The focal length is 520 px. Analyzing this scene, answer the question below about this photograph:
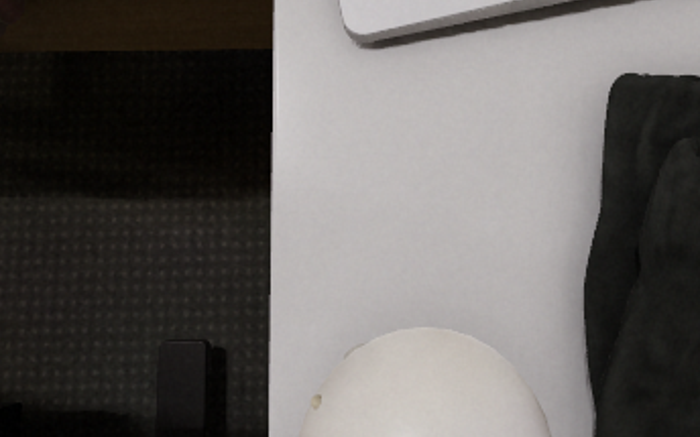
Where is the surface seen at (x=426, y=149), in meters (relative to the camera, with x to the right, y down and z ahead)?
(0.021, -0.019, 0.145)

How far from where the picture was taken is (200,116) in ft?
3.662

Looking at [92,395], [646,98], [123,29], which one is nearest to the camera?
[646,98]

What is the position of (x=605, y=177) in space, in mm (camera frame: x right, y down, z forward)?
(64, -10, 130)

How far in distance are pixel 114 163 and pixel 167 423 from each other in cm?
53.8

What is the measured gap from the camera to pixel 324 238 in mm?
143

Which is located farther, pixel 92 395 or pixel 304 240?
pixel 92 395

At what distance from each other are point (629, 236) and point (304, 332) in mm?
87

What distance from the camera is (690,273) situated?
0.118m

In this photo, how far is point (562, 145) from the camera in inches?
5.68

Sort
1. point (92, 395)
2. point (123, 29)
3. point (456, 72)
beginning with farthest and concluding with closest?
point (92, 395), point (123, 29), point (456, 72)

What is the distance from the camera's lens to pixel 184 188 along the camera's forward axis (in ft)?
3.599

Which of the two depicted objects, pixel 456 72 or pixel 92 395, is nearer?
pixel 456 72

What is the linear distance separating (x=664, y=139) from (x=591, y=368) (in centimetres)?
6.0

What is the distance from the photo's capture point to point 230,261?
1.074 meters

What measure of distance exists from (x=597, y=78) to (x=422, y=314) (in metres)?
0.083

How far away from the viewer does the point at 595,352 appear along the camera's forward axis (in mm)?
127

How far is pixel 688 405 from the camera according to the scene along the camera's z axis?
115 millimetres

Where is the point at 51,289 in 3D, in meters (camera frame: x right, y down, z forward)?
(-0.607, 0.146, 1.078)

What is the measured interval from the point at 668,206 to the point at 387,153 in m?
0.070

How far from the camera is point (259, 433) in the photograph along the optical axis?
3.370 ft
